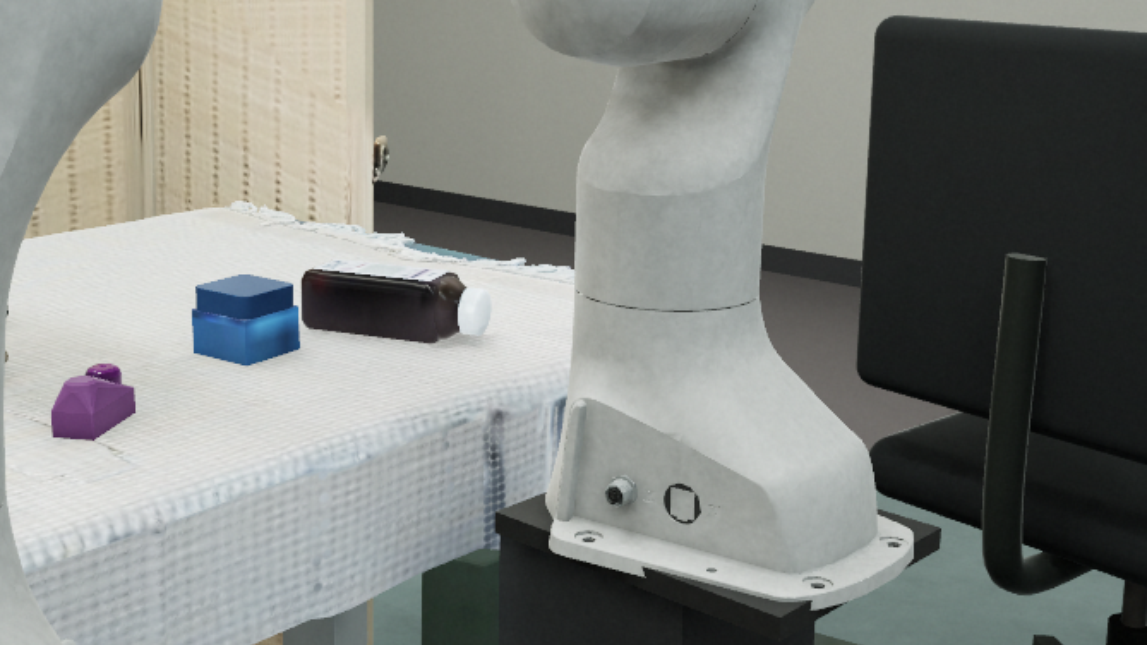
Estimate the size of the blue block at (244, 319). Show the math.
Actual span: about 8.7 cm
Opposite edges: (192, 319), (298, 319)
Apparent span = 298 - 192 = 106 px
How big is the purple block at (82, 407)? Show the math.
Actual span: about 6.1 cm
Opposite edges: (51, 429), (121, 382)
Apparent span = sqrt((121 - 51)^2 + (429 - 382)^2) = 84 px
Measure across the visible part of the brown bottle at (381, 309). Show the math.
Actual span: about 6.7 cm
Opposite edges: (378, 337), (386, 264)
Apparent span = sqrt((386 - 378)^2 + (337 - 264)^2) = 73 px
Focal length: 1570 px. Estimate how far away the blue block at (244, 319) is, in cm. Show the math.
Depth = focal length * actual span / apparent span = 1570 * 8.7 / 106 = 128.9 cm
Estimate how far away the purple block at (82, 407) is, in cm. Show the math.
Depth = focal length * actual span / apparent span = 1570 * 6.1 / 84 = 114.0 cm
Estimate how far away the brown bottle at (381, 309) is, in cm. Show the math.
Depth = focal length * actual span / apparent span = 1570 * 6.7 / 73 = 144.1 cm
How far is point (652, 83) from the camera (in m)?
0.939
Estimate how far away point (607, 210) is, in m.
0.896
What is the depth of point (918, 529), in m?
0.929
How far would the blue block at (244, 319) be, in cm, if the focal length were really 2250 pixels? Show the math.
Depth = focal length * actual span / apparent span = 2250 * 8.7 / 106 = 184.7 cm
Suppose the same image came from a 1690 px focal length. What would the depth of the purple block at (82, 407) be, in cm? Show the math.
Depth = focal length * actual span / apparent span = 1690 * 6.1 / 84 = 122.7 cm
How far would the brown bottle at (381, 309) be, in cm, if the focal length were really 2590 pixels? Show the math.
Depth = focal length * actual span / apparent span = 2590 * 6.7 / 73 = 237.7 cm
